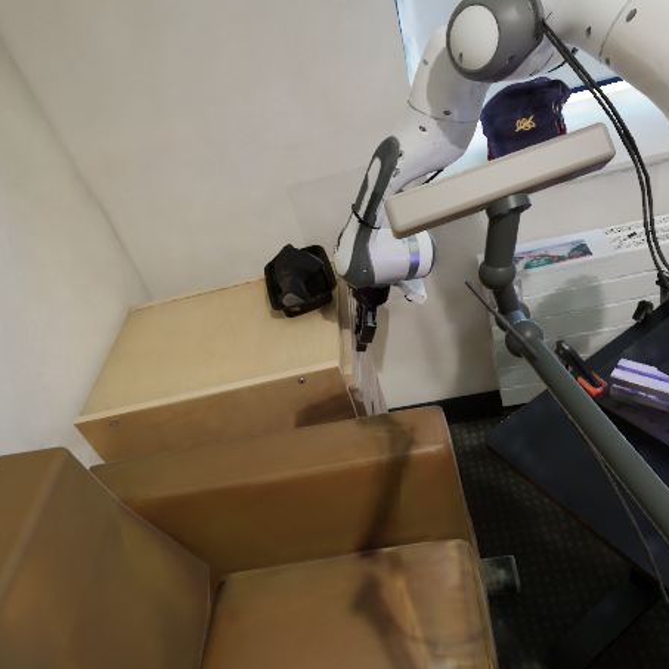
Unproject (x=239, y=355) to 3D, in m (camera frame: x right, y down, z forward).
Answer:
(-0.196, 0.043, 1.218)

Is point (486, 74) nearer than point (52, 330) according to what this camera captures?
Yes

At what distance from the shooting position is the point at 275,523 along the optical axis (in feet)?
3.546

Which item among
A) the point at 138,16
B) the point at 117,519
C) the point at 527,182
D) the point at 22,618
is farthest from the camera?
the point at 138,16

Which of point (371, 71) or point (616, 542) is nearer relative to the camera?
point (616, 542)

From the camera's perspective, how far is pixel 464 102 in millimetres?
824

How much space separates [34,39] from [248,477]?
0.985 m

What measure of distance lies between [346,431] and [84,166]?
895mm

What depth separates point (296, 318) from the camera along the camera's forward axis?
1.266 meters

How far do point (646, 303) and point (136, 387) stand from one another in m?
0.979

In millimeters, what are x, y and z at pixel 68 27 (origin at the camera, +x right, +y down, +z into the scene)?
(-533, -616, 1195)

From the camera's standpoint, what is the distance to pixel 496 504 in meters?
1.621

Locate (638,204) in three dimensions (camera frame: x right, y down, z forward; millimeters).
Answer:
(732, -312, 1400)

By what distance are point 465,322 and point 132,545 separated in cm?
103.1

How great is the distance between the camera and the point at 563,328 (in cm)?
147.7

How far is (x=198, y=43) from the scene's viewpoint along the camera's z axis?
3.958 feet

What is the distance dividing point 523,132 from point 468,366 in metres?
0.685

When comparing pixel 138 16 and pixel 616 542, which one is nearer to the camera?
pixel 616 542

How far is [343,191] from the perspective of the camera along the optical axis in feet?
4.591

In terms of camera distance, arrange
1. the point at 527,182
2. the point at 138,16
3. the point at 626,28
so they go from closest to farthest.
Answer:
the point at 527,182 < the point at 626,28 < the point at 138,16

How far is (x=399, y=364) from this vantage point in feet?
5.706

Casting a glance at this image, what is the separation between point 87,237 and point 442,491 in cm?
97.4

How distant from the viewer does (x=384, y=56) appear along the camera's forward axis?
1212 mm
